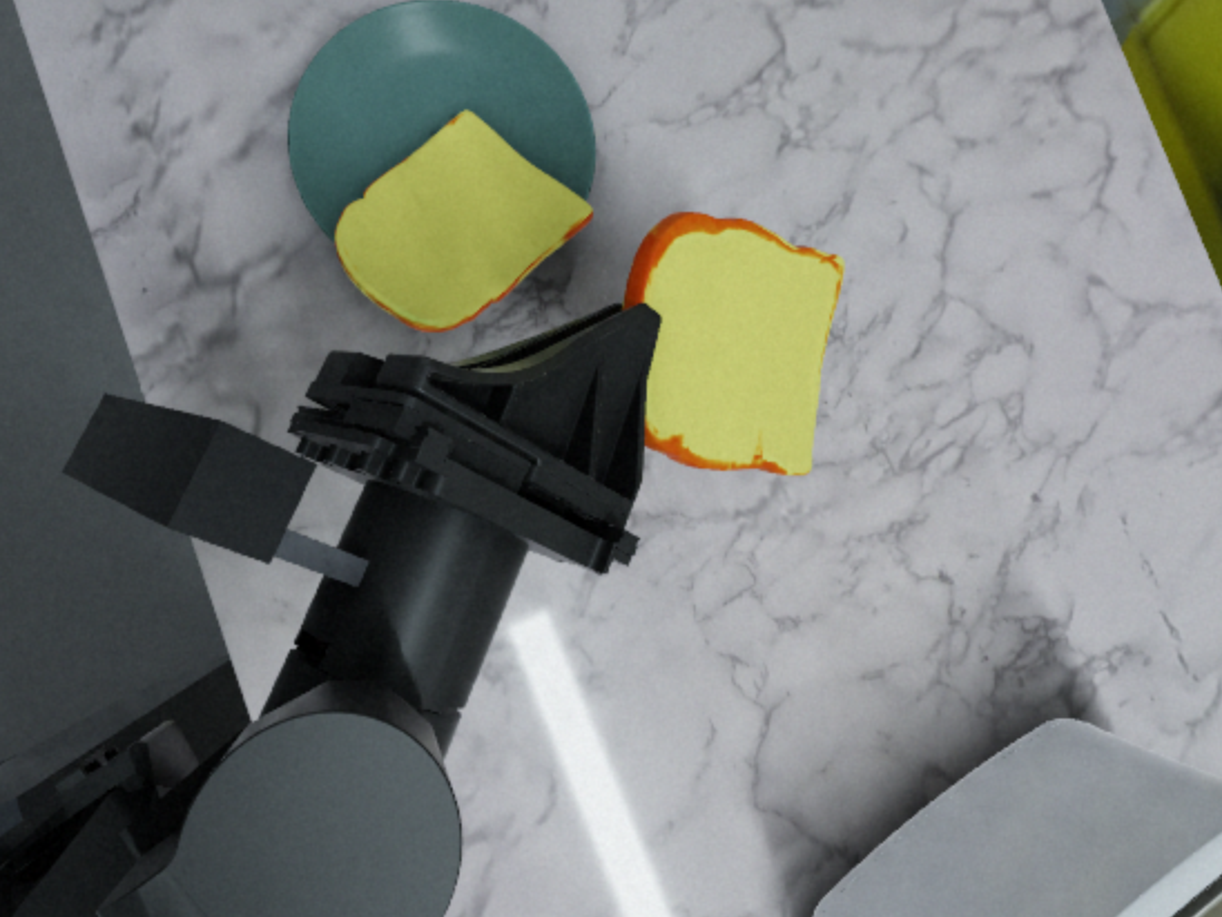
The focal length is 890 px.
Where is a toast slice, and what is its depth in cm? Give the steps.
Pixel: (703, 288)
Endpoints: (702, 468), (745, 219)
Size in the image = sqrt((745 - 702)^2 + (468 - 219)^2) = 253 px
Actual size: about 10.4 cm
Depth = focal length * actual size / size in the image = 890 * 10.4 / 253 = 36.6 cm
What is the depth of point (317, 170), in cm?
52.4
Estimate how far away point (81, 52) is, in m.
0.52
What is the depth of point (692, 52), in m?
0.59
